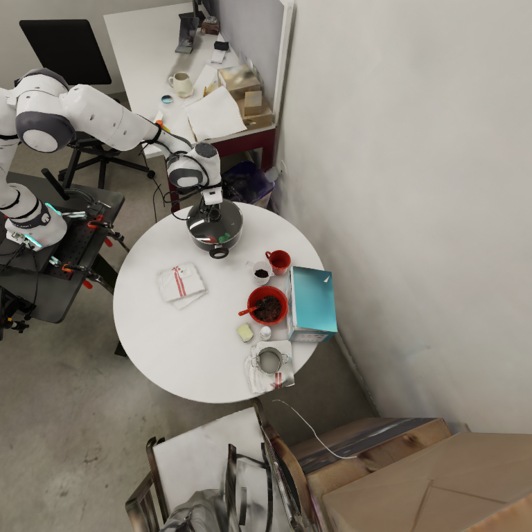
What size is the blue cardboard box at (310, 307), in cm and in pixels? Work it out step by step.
Physical size ~ 28.7 cm
Edges: (308, 268), (312, 342)
Apparent size = sqrt((312 - 308)**2 + (342 - 268)**2) = 74 px
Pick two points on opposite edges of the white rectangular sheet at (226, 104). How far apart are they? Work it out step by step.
Physical size ~ 26.8 cm
Edges: (222, 85), (233, 133)
Apparent size = sqrt((233 - 222)**2 + (133 - 85)**2) = 49 px
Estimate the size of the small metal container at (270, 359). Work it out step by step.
Physical size ~ 9.9 cm
Edges: (259, 370), (279, 351)
Apparent size = sqrt((279 - 259)**2 + (370 - 351)**2) = 28 px
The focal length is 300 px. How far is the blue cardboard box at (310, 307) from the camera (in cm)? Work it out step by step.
Depth = focal length * physical size / apparent size = 300 * 28.7 / 74 = 116.4 cm
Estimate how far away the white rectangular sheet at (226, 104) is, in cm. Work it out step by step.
Depth = focal length * physical size / apparent size = 300 * 26.8 / 49 = 164.1 cm
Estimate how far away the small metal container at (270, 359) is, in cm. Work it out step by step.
Depth = focal length * physical size / apparent size = 300 * 9.9 / 28 = 106.1 cm
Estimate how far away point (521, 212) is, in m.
0.685
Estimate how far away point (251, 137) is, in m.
1.772
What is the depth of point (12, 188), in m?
0.937
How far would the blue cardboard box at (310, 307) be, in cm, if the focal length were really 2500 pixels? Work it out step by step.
Depth = focal length * physical size / apparent size = 2500 * 28.7 / 74 = 969.6 cm
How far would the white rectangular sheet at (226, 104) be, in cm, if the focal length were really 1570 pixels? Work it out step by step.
Depth = focal length * physical size / apparent size = 1570 * 26.8 / 49 = 858.7 cm
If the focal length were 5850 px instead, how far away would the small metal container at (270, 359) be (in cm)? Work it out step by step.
Depth = focal length * physical size / apparent size = 5850 * 9.9 / 28 = 2068.4 cm
